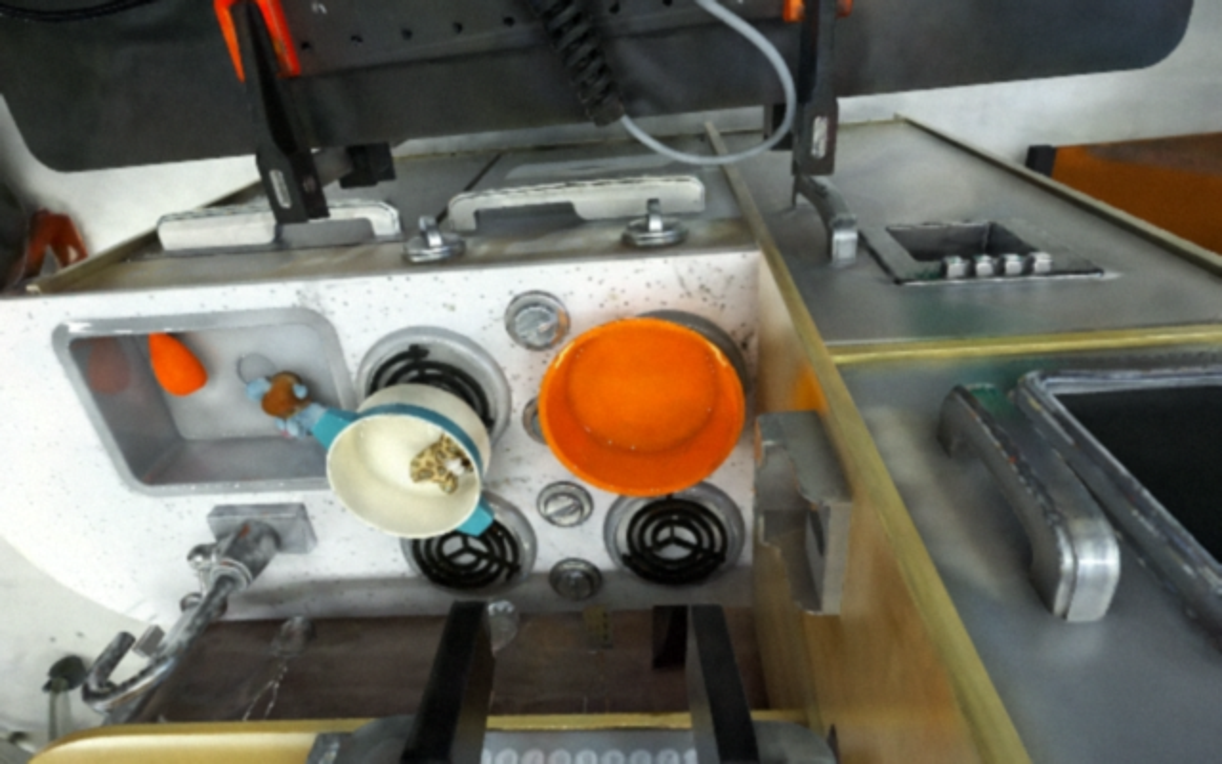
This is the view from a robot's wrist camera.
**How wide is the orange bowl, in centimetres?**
15.8

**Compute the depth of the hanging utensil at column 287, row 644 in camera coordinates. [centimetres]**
65.3

